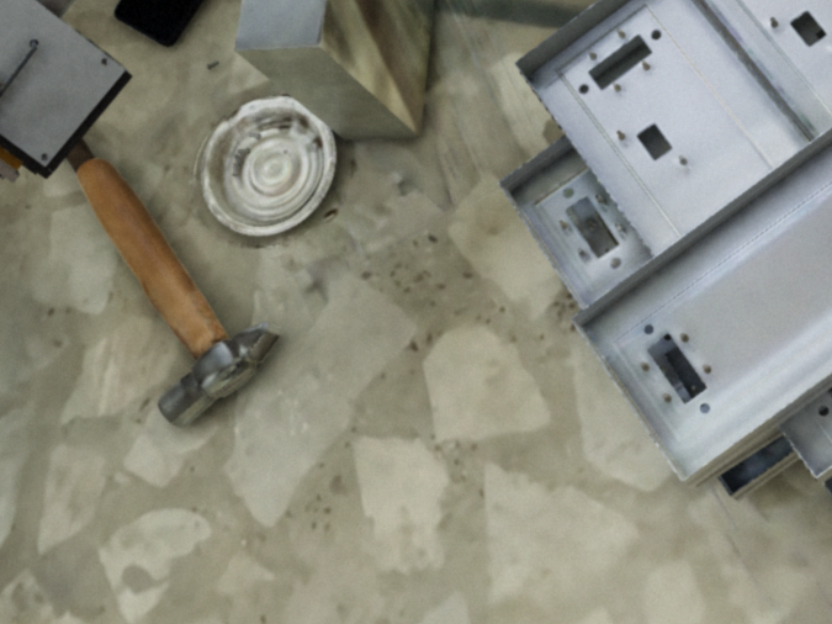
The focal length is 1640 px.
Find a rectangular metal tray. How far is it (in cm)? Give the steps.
Location: (711, 164)
Edges: (583, 160), (735, 48)
Size in pixels = √((735 − 583)² + (160 − 48)²) = 189 px
True size ≈ 13.9 cm
Distance = focal length × true size ÷ size in pixels = 1640 × 13.9 ÷ 189 = 120.6 cm
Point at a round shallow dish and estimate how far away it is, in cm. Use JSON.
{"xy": [305, 151], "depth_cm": 141.8}
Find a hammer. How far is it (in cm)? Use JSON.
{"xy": [168, 286], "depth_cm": 137.4}
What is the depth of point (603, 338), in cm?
113.7
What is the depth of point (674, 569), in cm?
121.8
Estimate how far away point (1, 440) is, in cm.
141.5
